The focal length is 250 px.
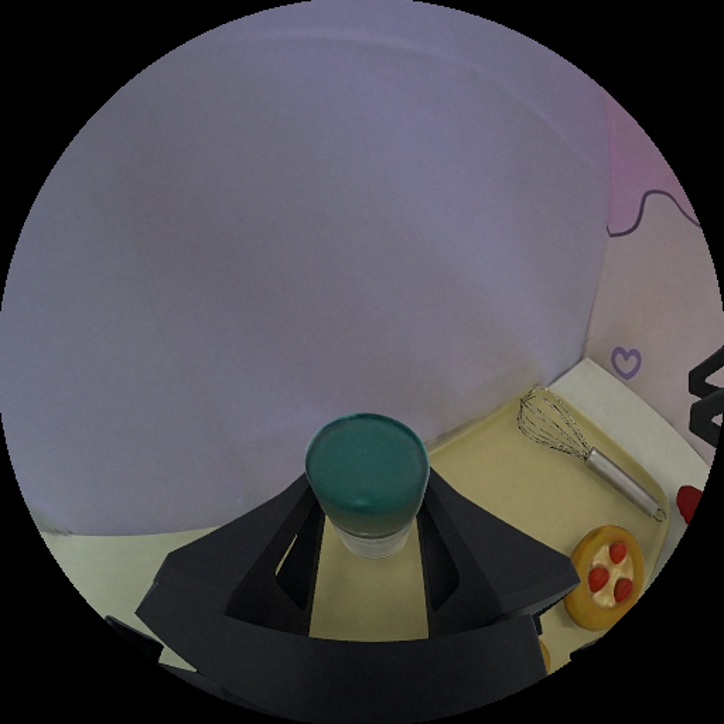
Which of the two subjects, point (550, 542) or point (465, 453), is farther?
point (465, 453)

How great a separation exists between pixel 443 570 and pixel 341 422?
2.61 inches

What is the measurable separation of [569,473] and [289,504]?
8.43 inches

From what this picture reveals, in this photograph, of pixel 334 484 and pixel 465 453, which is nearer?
pixel 334 484

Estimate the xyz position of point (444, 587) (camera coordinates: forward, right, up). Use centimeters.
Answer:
(5.9, 2.9, -7.8)

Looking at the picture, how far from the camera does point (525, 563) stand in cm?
3.0

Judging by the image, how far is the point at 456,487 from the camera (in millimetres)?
155

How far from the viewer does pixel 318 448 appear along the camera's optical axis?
0.07 meters

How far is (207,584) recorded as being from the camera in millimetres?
26

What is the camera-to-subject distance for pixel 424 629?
0.254 ft

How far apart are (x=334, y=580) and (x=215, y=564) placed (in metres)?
0.12

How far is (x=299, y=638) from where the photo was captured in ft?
0.07

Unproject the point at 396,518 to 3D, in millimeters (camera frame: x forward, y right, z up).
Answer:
(64, 10, -46)

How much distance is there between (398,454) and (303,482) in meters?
0.03

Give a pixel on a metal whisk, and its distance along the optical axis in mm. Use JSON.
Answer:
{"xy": [596, 465], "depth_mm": 127}

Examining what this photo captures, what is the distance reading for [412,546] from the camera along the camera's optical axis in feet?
0.41

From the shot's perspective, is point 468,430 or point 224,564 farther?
point 468,430

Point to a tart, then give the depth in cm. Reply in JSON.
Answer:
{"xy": [583, 542], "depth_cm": 8.0}

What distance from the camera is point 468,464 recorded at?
16.9cm
